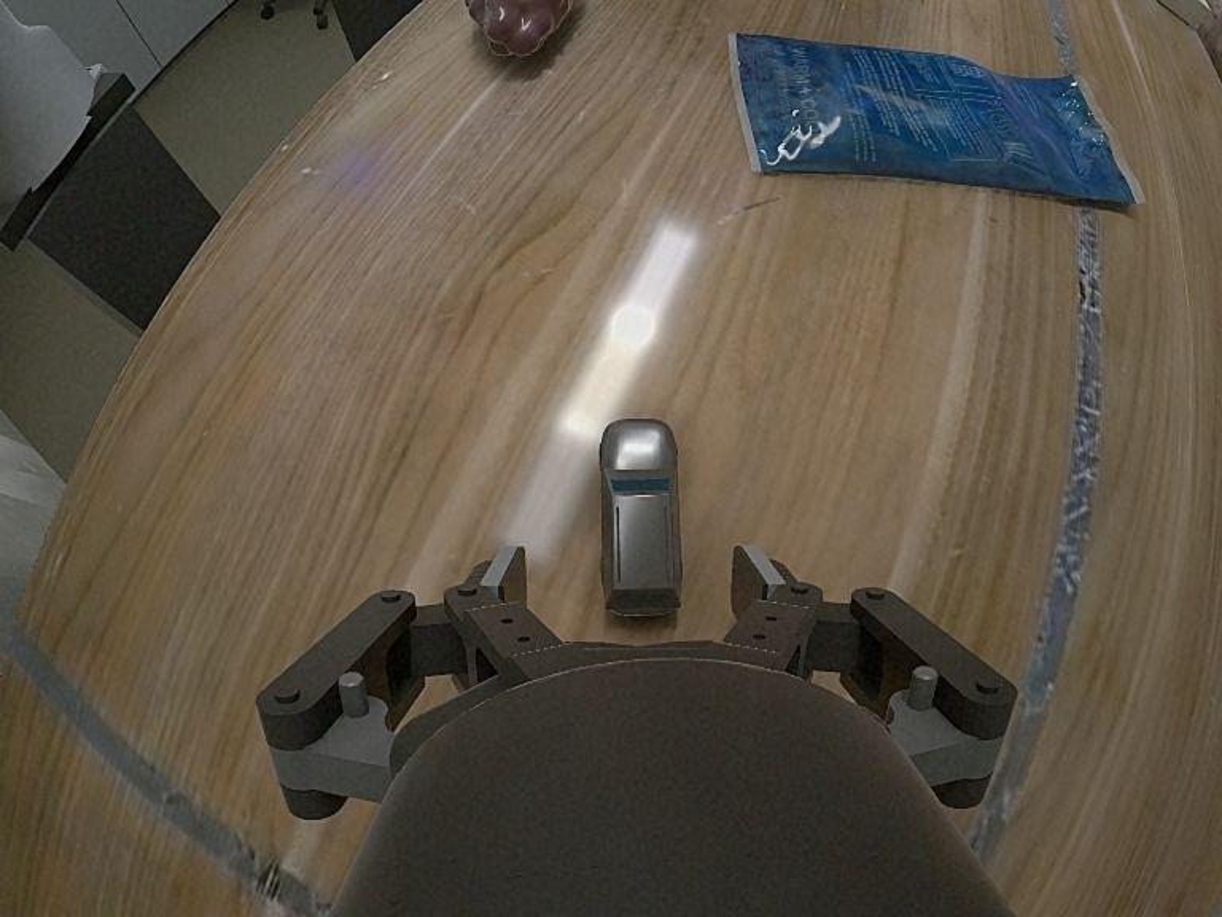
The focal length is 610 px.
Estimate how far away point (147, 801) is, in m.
0.197
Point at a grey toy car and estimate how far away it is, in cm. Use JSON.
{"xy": [635, 448], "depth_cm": 22.7}
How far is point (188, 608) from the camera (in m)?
0.224
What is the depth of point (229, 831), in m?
0.196
